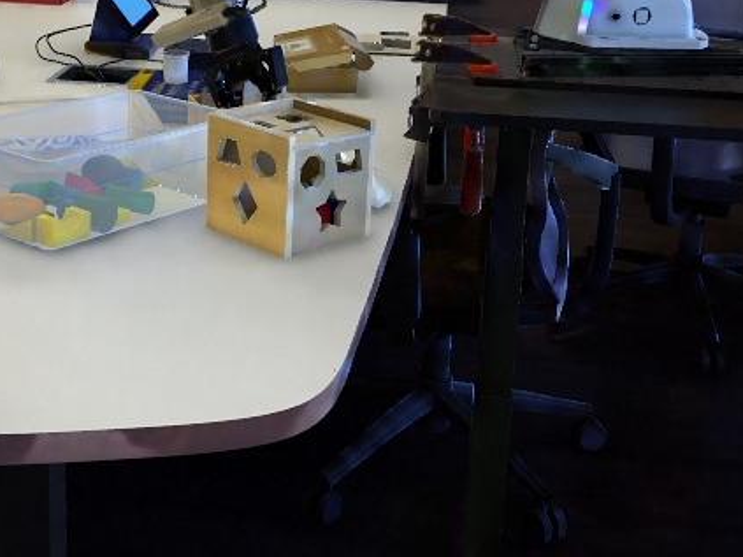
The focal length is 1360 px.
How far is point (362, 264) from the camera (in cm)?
152.4
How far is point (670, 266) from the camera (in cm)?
329.7
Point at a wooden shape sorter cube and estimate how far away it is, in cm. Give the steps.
Location: (239, 195)
Edges: (207, 175), (372, 179)
Size in pixels = √((372 − 207)² + (179 − 175)²) = 165 px
Physical size ≈ 19.4 cm
Depth = focal length × physical size / size in pixels = 1360 × 19.4 / 165 = 159.9 cm
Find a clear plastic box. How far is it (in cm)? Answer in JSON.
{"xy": [64, 199], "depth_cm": 152.1}
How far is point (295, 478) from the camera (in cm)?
256.2
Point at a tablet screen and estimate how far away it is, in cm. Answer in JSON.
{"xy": [125, 20], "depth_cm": 250.4}
